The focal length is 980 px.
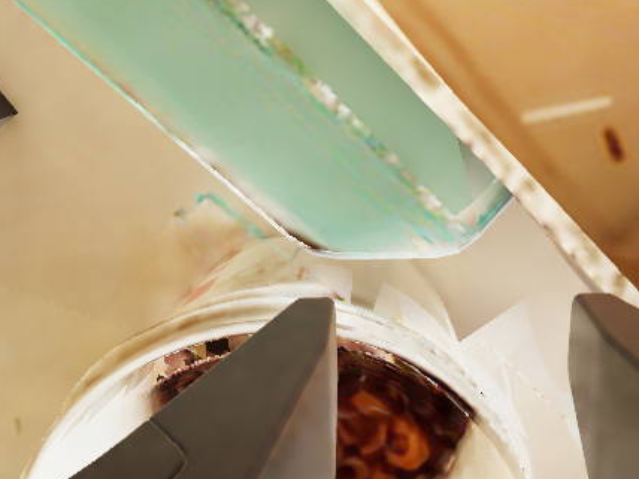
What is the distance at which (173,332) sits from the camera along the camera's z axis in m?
0.46

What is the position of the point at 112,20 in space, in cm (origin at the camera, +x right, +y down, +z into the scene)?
(-4.1, -4.4, 20.0)

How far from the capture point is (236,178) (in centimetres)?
20.9

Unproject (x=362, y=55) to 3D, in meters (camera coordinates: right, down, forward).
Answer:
(0.009, -0.037, 0.199)

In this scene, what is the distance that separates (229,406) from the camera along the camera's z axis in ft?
0.26

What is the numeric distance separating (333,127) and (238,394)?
0.419 feet

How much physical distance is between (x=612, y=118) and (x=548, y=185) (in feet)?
0.06

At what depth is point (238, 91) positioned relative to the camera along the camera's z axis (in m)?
0.20

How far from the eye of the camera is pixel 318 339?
0.09 metres

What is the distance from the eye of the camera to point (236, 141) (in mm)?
205

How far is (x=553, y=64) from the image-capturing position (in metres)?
0.19

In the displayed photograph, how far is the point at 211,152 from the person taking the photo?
207mm

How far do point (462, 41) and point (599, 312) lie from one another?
10.7cm

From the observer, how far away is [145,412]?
0.64m

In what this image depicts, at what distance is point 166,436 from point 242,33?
0.14m

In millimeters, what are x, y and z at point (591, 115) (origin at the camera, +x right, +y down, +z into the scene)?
(55, -25, 196)
